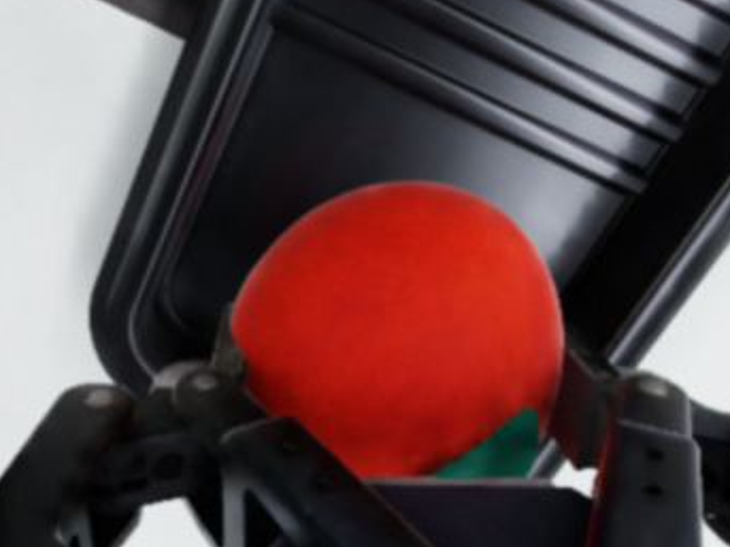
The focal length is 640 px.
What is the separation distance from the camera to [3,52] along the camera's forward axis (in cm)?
17.0

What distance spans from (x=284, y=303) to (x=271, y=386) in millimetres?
17

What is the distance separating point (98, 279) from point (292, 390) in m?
0.080

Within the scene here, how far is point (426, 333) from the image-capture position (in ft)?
0.391

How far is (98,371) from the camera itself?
0.208 m

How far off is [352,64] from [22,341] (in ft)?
0.461

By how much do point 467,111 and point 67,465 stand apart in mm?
147

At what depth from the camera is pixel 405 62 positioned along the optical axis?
18.5 cm

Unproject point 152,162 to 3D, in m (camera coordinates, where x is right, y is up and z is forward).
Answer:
(-0.056, 0.029, 0.159)

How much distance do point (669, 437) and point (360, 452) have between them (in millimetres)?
51

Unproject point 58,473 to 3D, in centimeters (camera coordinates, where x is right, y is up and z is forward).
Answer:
(-4.5, -2.9, 8.7)

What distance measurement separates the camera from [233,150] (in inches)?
7.41

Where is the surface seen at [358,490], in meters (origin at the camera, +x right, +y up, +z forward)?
(-0.001, -0.029, 0.085)

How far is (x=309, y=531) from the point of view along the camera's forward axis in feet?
0.256

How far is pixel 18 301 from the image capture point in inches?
7.72

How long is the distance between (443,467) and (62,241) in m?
0.138

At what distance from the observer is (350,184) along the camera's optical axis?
0.197 m

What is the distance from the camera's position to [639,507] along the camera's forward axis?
0.088 metres
